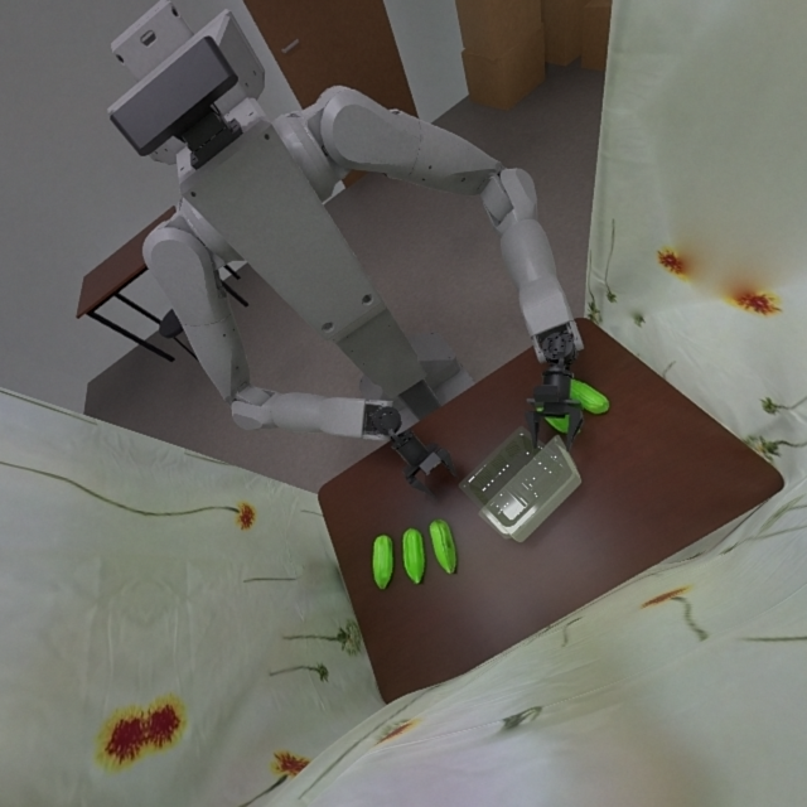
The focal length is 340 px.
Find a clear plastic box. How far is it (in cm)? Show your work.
Pixel: (518, 497)
Edge pixels: (484, 519), (562, 441)
Size in pixels = sqrt((562 - 484)^2 + (519 - 441)^2) = 110 px
Real size ≈ 22.4 cm
Distance from the camera = focal length * real size / size in pixels = 340 * 22.4 / 110 = 69.2 cm
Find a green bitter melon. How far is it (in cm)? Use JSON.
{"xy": [445, 557], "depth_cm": 83.1}
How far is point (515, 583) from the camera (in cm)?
79.0
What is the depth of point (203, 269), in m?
0.712
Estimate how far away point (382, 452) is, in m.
1.071
